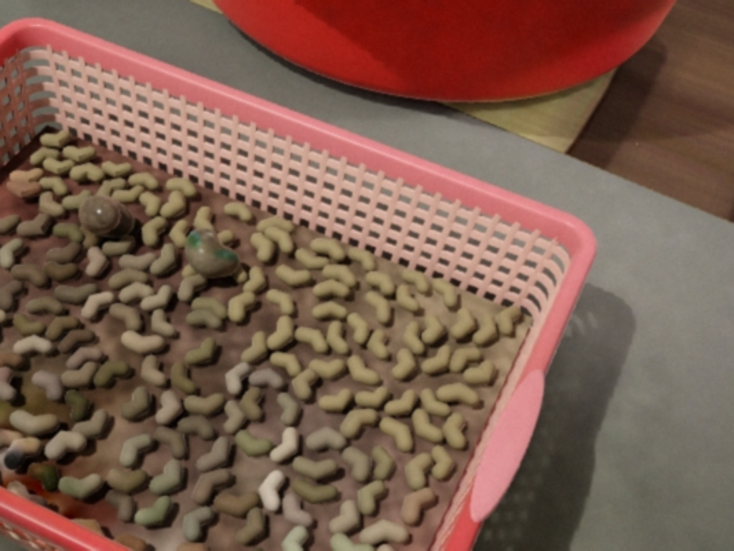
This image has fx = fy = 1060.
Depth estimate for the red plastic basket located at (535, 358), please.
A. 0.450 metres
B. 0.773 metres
A.

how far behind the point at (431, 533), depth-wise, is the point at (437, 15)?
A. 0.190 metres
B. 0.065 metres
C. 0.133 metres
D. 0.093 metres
C.

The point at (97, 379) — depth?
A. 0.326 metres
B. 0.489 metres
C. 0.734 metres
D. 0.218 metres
B.

